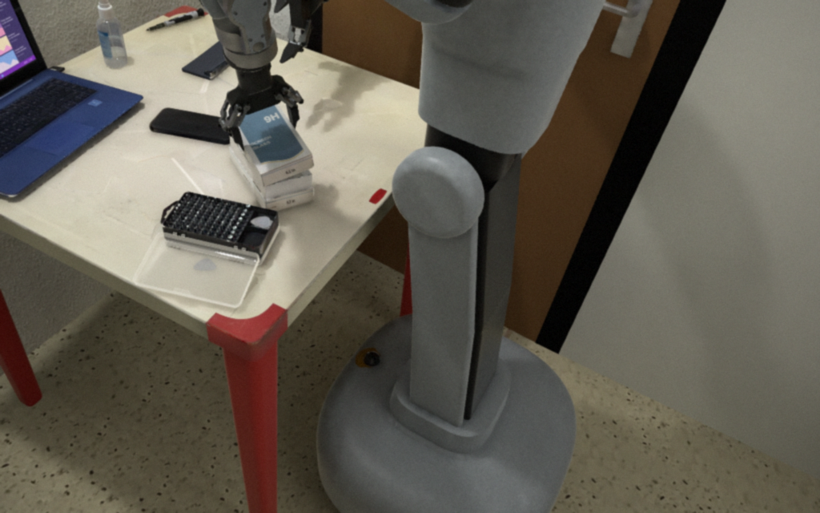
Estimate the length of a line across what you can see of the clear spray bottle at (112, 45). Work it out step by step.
Real size ≈ 9.9 cm
Edge pixels: (107, 20), (117, 68)
Size in the image = √((117 − 107)² + (68 − 20)²) = 49 px
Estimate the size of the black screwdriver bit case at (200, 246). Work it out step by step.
Real size ≈ 16.6 cm
Edge pixels: (155, 236), (262, 261)
Size in the image = √((262 − 155)² + (261 − 236)²) = 110 px
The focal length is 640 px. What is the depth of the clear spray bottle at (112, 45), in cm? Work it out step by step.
Distance from the camera = focal length × real size / size in the image = 640 × 9.9 / 49 = 129.3 cm
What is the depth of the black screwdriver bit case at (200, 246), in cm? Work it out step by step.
Distance from the camera = focal length × real size / size in the image = 640 × 16.6 / 110 = 96.6 cm
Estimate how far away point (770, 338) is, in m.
1.553
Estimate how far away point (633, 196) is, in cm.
150.7
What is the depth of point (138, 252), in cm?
98.3
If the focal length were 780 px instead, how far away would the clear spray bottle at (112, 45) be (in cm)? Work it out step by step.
Distance from the camera = focal length × real size / size in the image = 780 × 9.9 / 49 = 157.6 cm
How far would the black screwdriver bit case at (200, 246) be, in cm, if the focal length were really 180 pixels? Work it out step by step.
Distance from the camera = focal length × real size / size in the image = 180 × 16.6 / 110 = 27.2 cm
